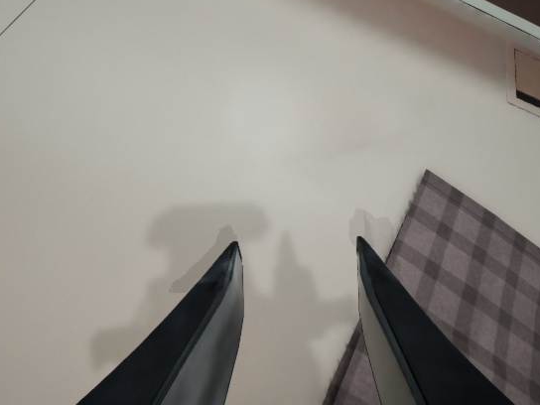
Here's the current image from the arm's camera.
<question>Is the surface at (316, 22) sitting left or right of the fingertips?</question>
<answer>right</answer>
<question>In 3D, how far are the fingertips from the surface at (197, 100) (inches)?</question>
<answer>8.6</answer>
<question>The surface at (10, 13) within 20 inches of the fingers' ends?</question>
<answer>Yes.</answer>
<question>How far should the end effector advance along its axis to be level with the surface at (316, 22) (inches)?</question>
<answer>12.5</answer>
